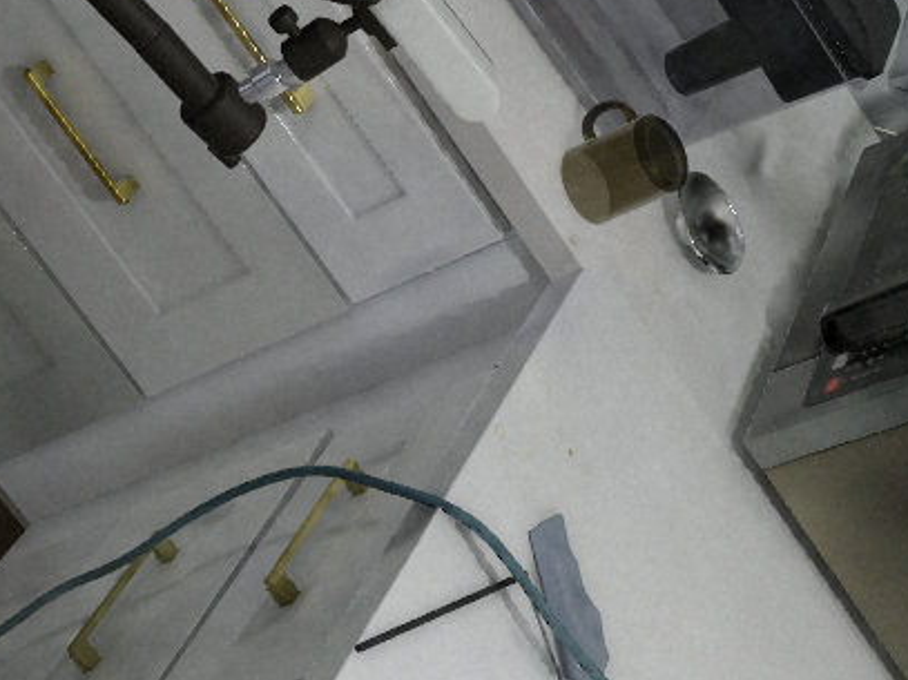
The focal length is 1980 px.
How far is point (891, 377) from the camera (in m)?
1.679
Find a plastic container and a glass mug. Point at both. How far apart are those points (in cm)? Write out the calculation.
Plastic container: at (694, 45), depth ~ 170.8 cm
Glass mug: at (619, 166), depth ~ 167.7 cm
Difference across the image ~ 12.3 cm
Depth difference = 170.8 - 167.7 = 3.1 cm
Total distance = sqrt(difference across the image**2 + depth difference**2) = sqrt(12.3**2 + 3.1**2) = 12.7 cm
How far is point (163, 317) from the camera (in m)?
1.903
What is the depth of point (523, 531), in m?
1.489
